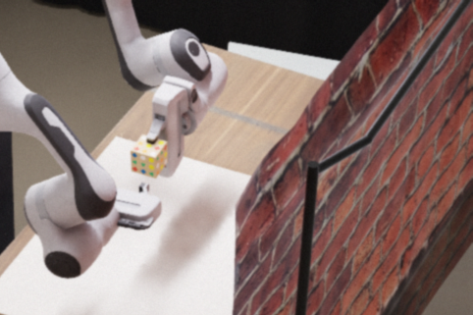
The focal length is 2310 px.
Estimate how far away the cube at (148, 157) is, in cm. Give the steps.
True size ≈ 6.2 cm
Edge pixels: (144, 174), (152, 144)
Size in pixels = √((152 - 144)² + (174 - 144)²) = 31 px
Depth = focal length · true size / size in pixels = 2310 · 6.2 / 31 = 462.0 cm
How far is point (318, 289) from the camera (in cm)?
404.9
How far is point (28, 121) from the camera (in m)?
4.125
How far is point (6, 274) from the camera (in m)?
4.554
